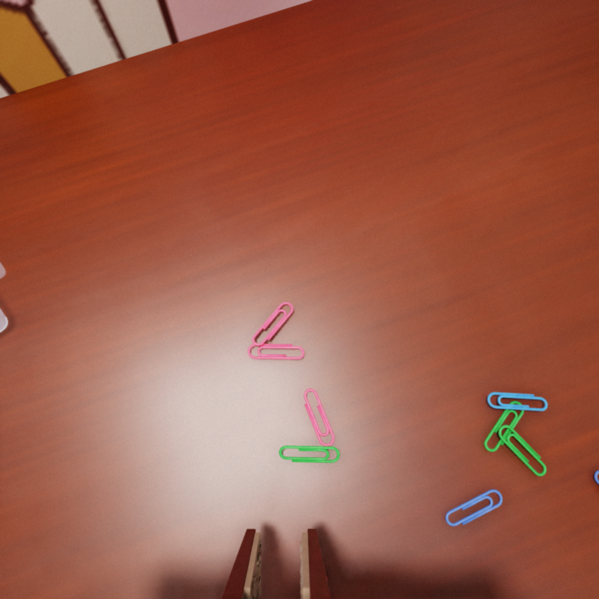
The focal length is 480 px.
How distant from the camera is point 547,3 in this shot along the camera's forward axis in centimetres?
29.9

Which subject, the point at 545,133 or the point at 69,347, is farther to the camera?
the point at 545,133

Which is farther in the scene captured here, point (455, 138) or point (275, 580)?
point (455, 138)

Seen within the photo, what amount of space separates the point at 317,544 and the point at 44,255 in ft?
0.650

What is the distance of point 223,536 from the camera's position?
0.213 m

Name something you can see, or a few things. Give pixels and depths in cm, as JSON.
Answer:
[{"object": "blue paper clip", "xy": [463, 505], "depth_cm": 21.3}, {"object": "pink paper clip", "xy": [271, 317], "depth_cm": 23.9}, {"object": "green paper clip", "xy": [316, 447], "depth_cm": 21.9}]

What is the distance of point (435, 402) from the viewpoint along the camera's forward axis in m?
0.229

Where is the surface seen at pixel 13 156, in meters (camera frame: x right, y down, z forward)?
(-0.163, -0.082, 0.272)

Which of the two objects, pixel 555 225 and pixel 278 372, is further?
pixel 555 225

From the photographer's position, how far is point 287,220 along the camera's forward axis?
0.258 metres

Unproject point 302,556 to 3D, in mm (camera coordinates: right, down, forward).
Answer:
(1, 92, 171)

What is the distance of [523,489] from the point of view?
8.54 inches

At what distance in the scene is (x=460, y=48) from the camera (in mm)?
289

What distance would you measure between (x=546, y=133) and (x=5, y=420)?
1.061 ft

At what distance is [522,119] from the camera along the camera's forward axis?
10.80 inches

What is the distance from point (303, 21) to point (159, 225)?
0.159 meters

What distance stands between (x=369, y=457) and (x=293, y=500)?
0.040 m

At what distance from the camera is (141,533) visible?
214 mm
